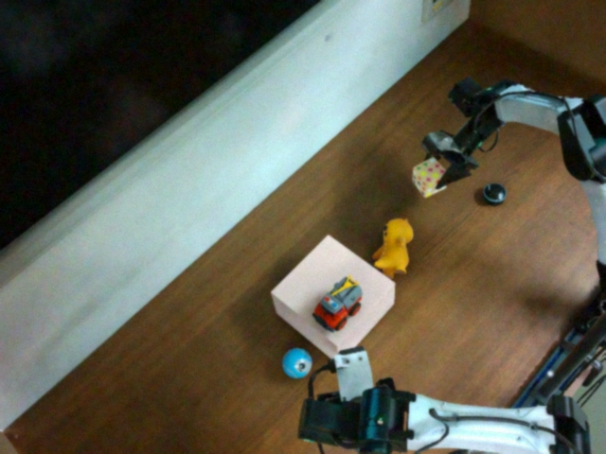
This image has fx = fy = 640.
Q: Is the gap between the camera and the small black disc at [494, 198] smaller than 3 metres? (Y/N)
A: Y
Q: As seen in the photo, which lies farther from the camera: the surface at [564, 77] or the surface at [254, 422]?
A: the surface at [564, 77]
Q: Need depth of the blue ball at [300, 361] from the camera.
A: 1.29 metres
